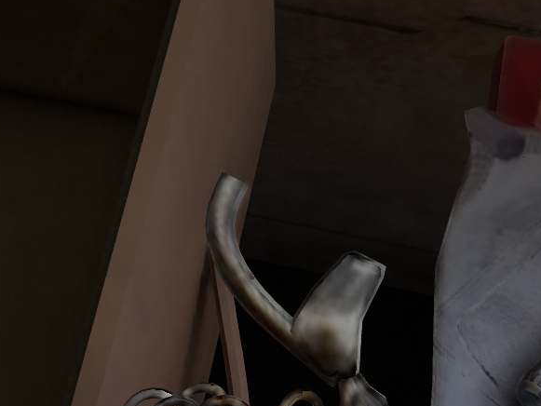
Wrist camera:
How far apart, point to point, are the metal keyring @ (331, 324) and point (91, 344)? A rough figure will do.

6 cm

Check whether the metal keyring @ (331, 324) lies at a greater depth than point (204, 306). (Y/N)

N

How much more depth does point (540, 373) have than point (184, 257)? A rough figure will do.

7 cm

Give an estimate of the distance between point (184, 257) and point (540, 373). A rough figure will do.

13 cm

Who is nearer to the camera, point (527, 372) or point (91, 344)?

Point (91, 344)

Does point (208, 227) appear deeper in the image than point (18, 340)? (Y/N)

N

